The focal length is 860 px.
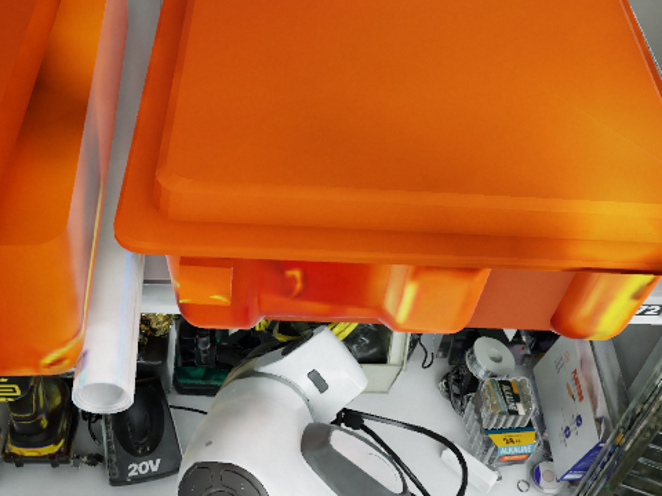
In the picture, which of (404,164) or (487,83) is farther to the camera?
(487,83)

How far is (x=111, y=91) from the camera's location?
2.201 ft

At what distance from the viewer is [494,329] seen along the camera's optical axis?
3.452ft

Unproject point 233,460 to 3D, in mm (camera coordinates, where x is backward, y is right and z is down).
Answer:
(-581, -65, 143)

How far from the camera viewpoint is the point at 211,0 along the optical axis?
0.615m

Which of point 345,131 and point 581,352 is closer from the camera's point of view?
point 345,131

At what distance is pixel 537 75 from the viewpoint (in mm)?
591

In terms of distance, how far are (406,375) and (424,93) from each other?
618 mm

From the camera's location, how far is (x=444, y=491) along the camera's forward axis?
3.335 feet

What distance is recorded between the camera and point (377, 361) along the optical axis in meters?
1.036

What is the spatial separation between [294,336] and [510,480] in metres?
0.314

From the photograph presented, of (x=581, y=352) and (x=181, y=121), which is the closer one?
(x=181, y=121)

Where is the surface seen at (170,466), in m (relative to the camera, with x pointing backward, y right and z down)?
(-0.996, -0.184, 0.250)

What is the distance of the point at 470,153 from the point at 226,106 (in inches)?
6.08

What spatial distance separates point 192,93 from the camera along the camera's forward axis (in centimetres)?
54.5

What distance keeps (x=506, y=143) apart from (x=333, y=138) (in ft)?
0.362

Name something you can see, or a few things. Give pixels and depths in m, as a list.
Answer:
- white printed box (570,368): 0.990 m
- small battery pack (516,400): 0.990 m

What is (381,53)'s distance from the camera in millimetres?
591
